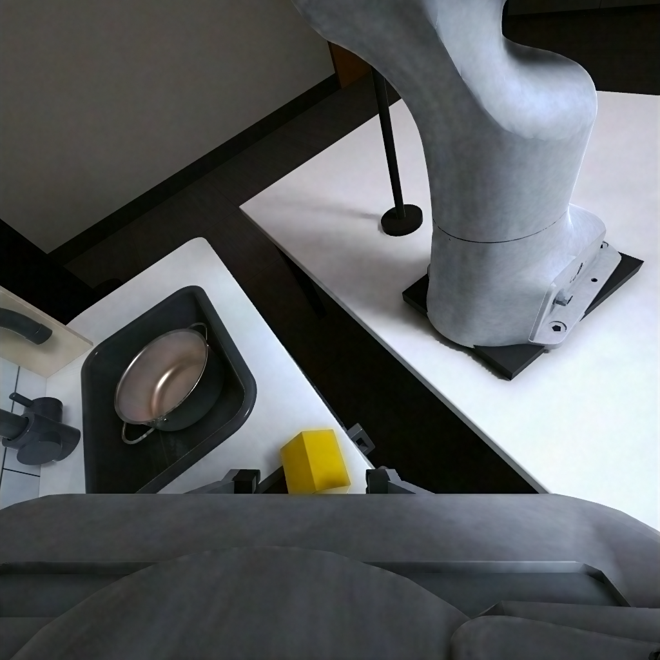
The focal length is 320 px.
(1) So how far away from us is the pot @ (151,385) in this picture?
Solution: The camera is 0.408 m from the pot @ (151,385).
(2) Let me know the depth of the point at (284,232).
Solution: That's 0.647 m.
(3) If you measured straight from the tap lever @ (44,400) to the yellow block @ (323,461) with a ruler, what would you get?
Solution: About 0.318 m apart.
(4) What's the depth to the tap lever @ (44,400)?
Solution: That's 0.328 m.
(5) what is distance between the faucet @ (40,333) and the pot @ (151,385)
Solution: Estimated: 0.125 m.
(6) The faucet @ (40,333) is how far from the camera?
Solution: Close to 0.345 m.
(7) Find the depth of the yellow block @ (323,461).
Solution: About 0.204 m.
(8) What distance separates the point at (270,509) from the camera?
Solution: About 0.100 m.
